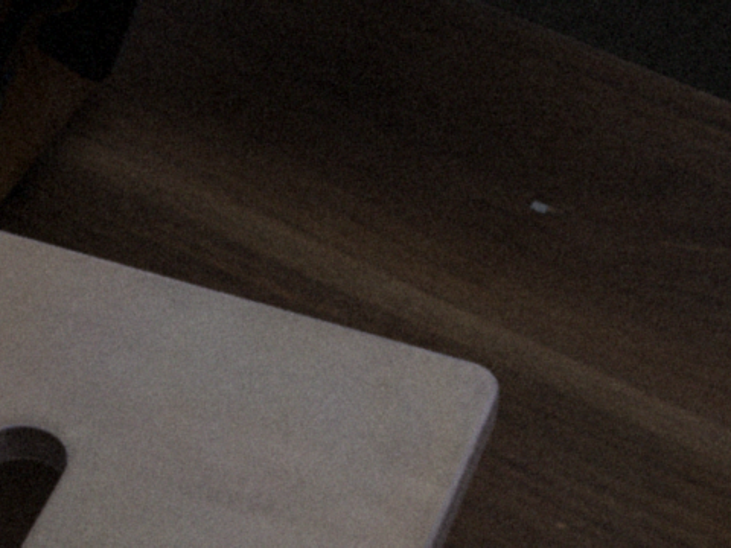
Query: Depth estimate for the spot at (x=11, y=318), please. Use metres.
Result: 0.503 m
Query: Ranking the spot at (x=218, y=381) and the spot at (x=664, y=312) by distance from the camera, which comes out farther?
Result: the spot at (x=664, y=312)
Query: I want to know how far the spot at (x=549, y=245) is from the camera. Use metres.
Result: 0.684 m
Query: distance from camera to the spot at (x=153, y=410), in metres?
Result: 0.489 m
